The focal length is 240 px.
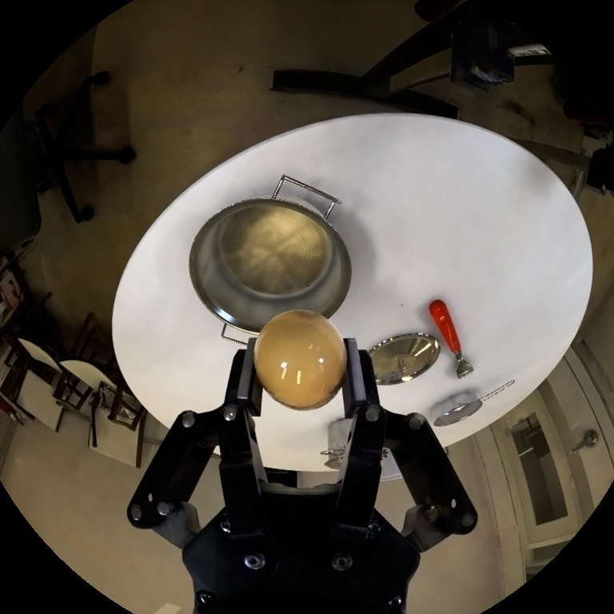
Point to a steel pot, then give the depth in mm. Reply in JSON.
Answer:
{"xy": [231, 251], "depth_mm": 171}

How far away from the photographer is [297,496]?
0.217 ft

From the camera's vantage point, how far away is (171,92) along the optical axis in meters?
0.517

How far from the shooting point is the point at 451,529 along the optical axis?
5.0 centimetres

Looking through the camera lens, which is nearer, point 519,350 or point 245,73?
point 519,350

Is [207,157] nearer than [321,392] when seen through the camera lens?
No

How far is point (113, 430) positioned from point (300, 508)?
5.679ft

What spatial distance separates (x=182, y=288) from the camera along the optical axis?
19.2 cm

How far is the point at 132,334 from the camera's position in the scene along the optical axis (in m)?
0.232

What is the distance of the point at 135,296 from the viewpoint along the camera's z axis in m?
0.196

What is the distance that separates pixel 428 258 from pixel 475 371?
24.2 centimetres

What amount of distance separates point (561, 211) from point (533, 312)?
145 millimetres

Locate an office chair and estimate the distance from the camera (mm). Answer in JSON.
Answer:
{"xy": [128, 151], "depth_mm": 604}

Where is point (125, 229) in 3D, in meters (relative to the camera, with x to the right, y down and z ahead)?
(-0.829, -0.355, 0.851)

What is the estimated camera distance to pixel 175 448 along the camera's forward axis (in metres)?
0.075

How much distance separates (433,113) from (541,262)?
71.7 cm

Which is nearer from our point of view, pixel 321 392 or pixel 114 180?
pixel 321 392

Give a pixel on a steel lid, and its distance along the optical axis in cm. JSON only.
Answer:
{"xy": [419, 350], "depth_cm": 25.1}

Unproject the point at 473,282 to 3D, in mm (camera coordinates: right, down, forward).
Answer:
(158, -23, 192)

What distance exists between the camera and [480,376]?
1.029 feet
